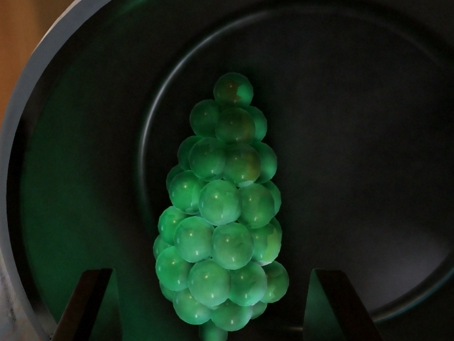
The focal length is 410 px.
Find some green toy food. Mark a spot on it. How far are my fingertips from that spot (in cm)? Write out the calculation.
Where the fingertips would meet: at (213, 290), depth ~ 9.8 cm
Green toy food: at (229, 224), depth ~ 11.3 cm
Ahead = object depth - fingertip depth = 11.3 - 9.8 = 1.5 cm
Right of the fingertips ~ 0.5 cm
Down from the fingertips ~ -1.6 cm
Straight-line distance = sqrt(ahead**2 + right**2 + down**2) = sqrt(1.5**2 + 0.5**2 + (-1.6)**2) = 2.2 cm
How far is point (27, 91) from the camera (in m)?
0.077
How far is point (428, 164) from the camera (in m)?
0.120
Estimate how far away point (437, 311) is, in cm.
12.8
